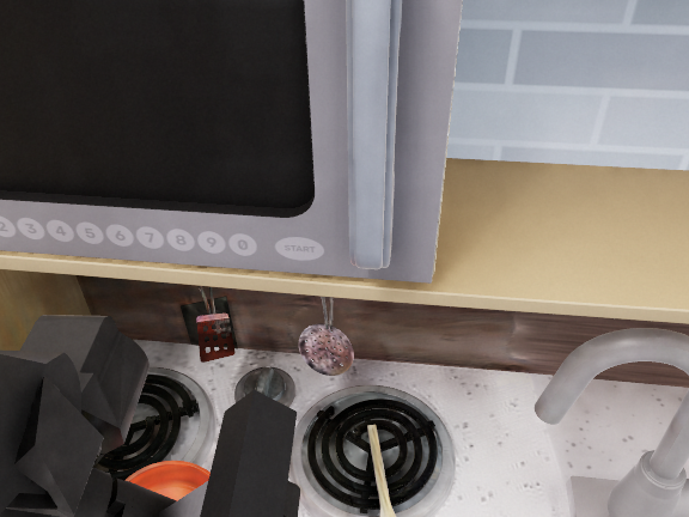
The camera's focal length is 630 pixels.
depth at the tap spout at pixel 558,402 (cm):
38.5
point 52,175 range from camera (cm):
31.0
point-to-point distance the hanging strainer at pixel 351,353–the tap spout at pixel 558,402 (cm):
16.9
nearer of point 264,490 and the hanging perforated utensil at pixel 208,317:
point 264,490
distance from point 225,46 to the hanging perforated utensil at pixel 208,317 (cm):
28.9
closest between the hanging strainer at pixel 351,353 and point 334,129:
point 334,129
point 425,277 vs point 225,46 farther:
point 425,277
depth reading for point 456,431 (cm):
53.2
